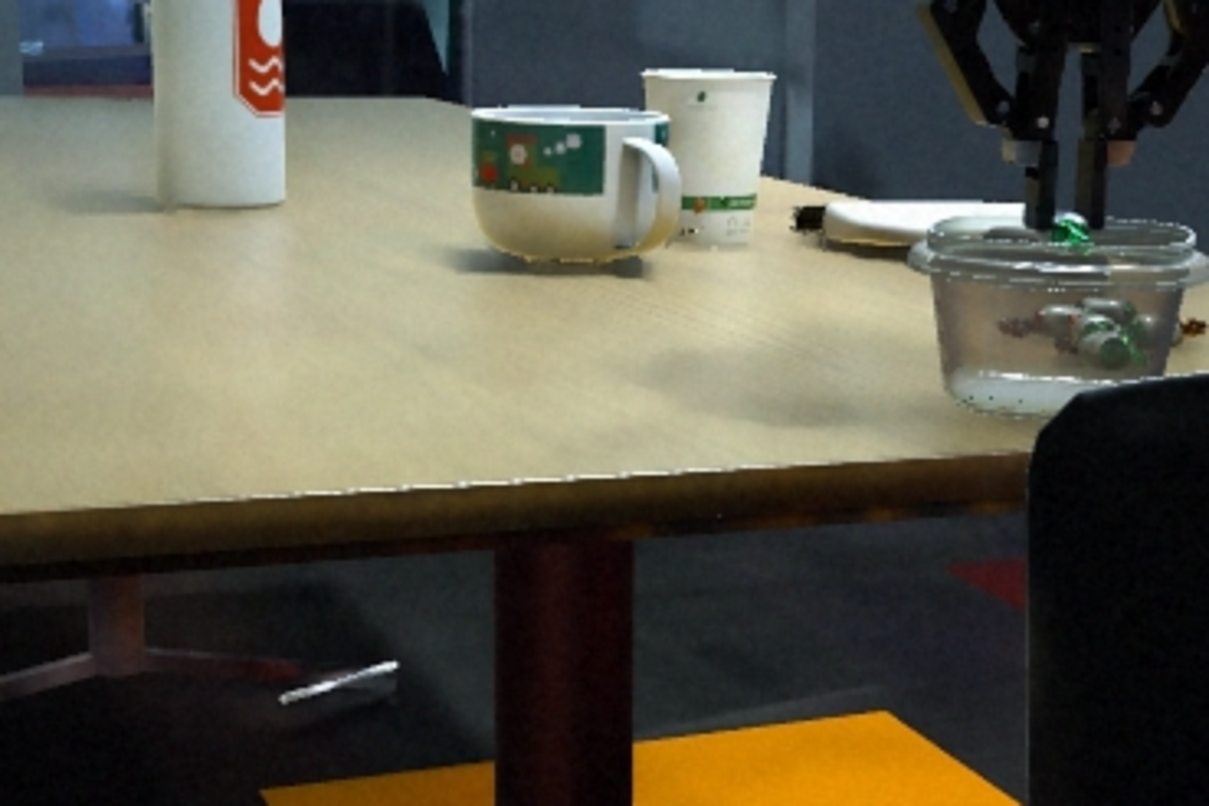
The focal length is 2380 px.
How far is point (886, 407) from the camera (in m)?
1.00
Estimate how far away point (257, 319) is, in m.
1.19
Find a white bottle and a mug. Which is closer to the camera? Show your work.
White bottle: pixel (211, 158), depth ≈ 165.3 cm
Mug: pixel (594, 181), depth ≈ 138.6 cm
Compare the depths: 138.6 < 165.3
Closer to the camera: mug
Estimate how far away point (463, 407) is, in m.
0.98
